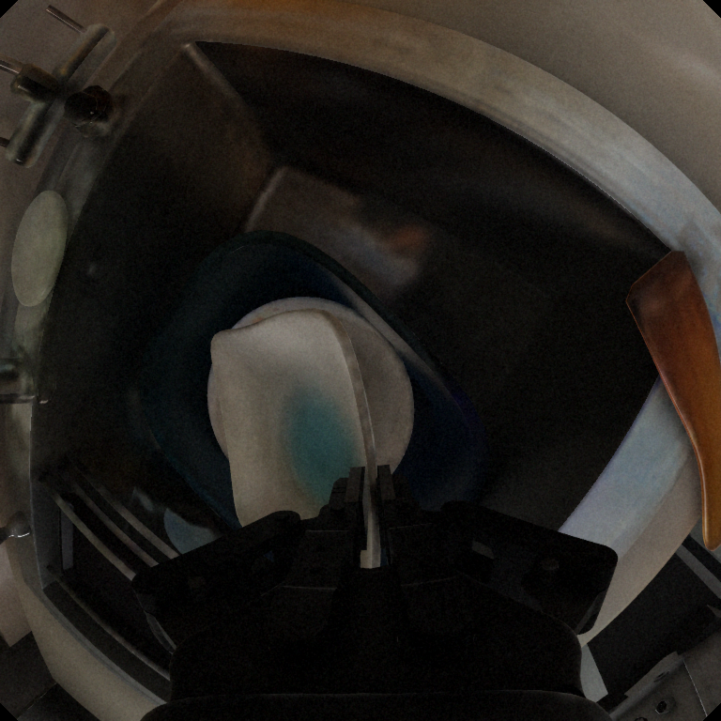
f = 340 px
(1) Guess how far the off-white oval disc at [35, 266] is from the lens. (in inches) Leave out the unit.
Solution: 6.4
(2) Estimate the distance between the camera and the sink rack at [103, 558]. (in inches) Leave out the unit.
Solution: 10.1
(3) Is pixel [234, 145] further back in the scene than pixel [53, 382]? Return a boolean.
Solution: True
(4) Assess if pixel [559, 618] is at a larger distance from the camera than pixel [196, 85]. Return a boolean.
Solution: False
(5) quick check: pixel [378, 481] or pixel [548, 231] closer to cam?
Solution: pixel [378, 481]
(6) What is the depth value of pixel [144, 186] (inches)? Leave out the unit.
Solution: 8.3
